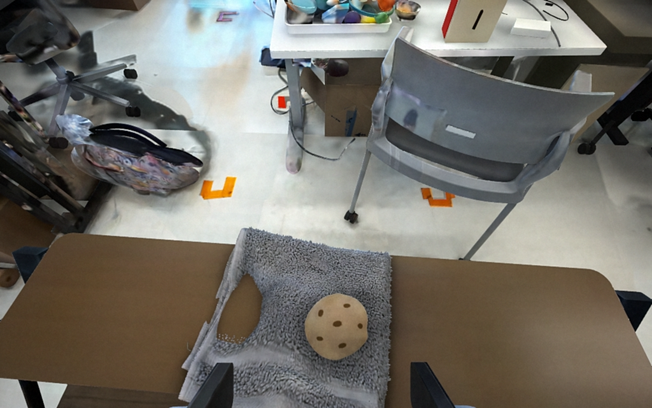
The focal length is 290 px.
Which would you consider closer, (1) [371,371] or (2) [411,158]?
(1) [371,371]

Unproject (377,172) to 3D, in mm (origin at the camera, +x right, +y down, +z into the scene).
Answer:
(266, -162, 1475)

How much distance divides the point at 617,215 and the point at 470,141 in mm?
1175

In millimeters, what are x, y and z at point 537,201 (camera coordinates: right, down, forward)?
(1022, -14, 1393)

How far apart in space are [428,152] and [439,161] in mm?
45

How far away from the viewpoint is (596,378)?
262 mm

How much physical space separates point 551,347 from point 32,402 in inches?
21.88

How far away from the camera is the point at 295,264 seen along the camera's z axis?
0.308 m

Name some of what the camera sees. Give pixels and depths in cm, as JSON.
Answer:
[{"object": "beige toy", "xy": [334, 327], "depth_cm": 23.4}, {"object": "side chair", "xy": [496, 139], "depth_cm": 73.9}]

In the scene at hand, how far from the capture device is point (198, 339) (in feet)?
0.905

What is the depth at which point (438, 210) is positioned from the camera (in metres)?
1.353

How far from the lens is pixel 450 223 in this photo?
131.7 cm

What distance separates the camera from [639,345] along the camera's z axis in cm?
27.7

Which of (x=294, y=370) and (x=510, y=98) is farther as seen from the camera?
(x=510, y=98)

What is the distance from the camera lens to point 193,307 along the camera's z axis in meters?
0.294

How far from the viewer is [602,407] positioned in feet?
0.819

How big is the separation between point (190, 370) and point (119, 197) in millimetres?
1419

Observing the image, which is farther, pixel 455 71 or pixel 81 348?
pixel 455 71
